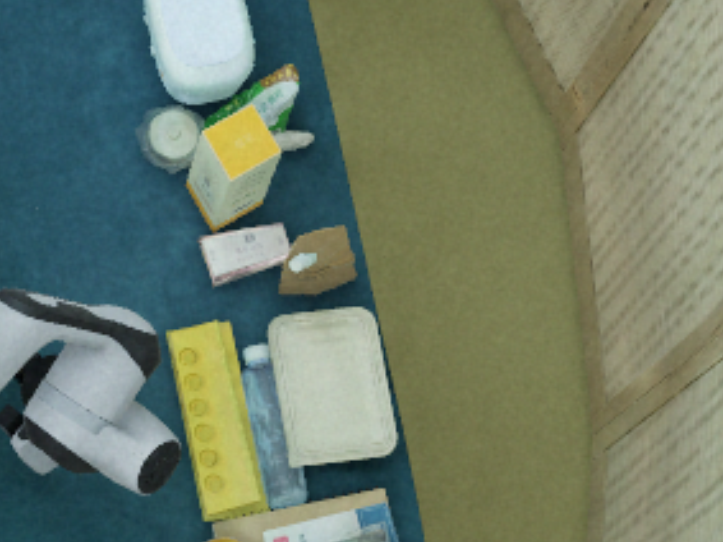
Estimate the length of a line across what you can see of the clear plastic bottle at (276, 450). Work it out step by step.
Real span: about 18.3 cm
Opposite edges: (258, 358), (288, 506)
Span in the image = sqrt((288 - 258)^2 + (506 - 358)^2) = 151 px
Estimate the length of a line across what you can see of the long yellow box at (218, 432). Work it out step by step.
Real span: about 24.0 cm
Opposite edges: (196, 326), (237, 518)
Span in the image = sqrt((237 - 196)^2 + (518 - 326)^2) = 196 px
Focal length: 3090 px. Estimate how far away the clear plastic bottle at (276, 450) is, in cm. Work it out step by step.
Depth = focal length * real span / span in the image = 3090 * 18.3 / 151 = 374.5 cm
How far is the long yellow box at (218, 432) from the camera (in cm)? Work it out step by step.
Depth = focal length * real span / span in the image = 3090 * 24.0 / 196 = 378.4 cm
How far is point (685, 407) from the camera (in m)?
3.973
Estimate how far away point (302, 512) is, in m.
3.707
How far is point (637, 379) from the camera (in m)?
4.237
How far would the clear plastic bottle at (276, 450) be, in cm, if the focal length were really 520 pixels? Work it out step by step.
Depth = focal length * real span / span in the image = 520 * 18.3 / 151 = 63.0 cm
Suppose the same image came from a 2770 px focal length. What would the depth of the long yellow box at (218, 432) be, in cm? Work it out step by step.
Depth = focal length * real span / span in the image = 2770 * 24.0 / 196 = 339.2 cm
